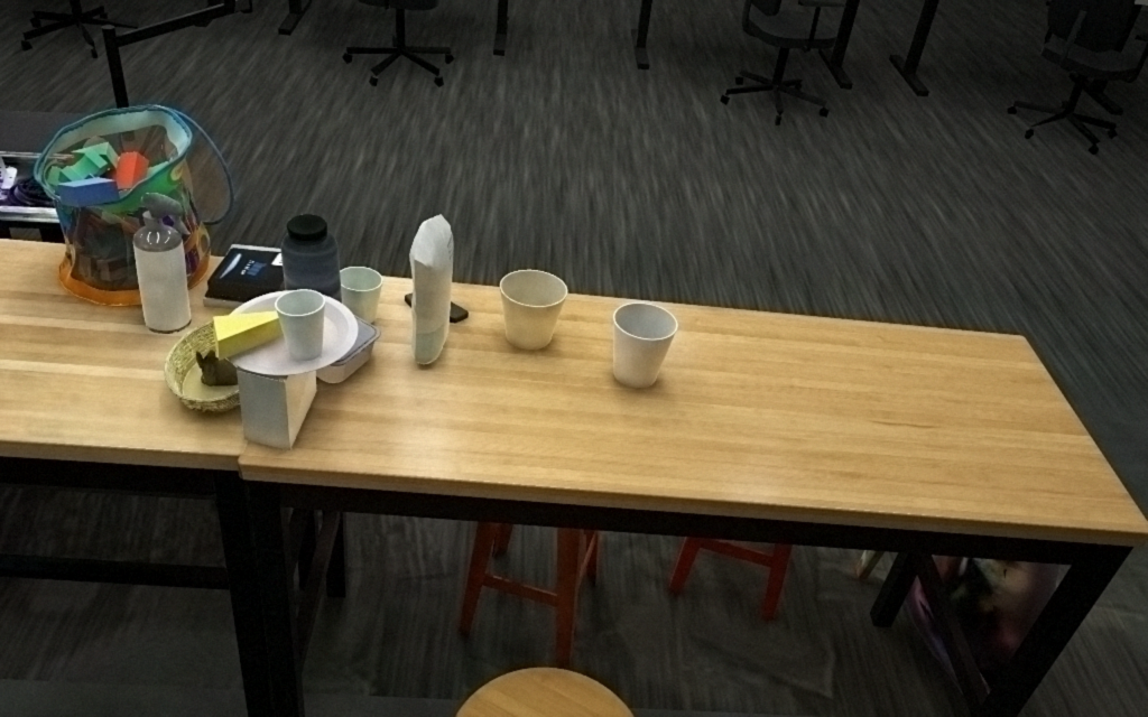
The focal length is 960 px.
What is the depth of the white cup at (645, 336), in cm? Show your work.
Physical span ~ 16.0 cm
Edges: (645, 303), (645, 387)
Span in pixels = 387 - 303 = 84 px
Distance = focal length * physical span / span in pixels = 960 * 16.0 / 84 = 182.9 cm
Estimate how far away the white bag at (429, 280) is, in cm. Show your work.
Physical span ~ 27.7 cm
Edges: (426, 364), (433, 217)
Span in pixels = sqrt((433 - 426)**2 + (364 - 217)**2) = 147 px
Distance = focal length * physical span / span in pixels = 960 * 27.7 / 147 = 180.9 cm
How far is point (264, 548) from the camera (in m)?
1.689
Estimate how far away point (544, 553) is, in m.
2.770
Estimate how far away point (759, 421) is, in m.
1.796
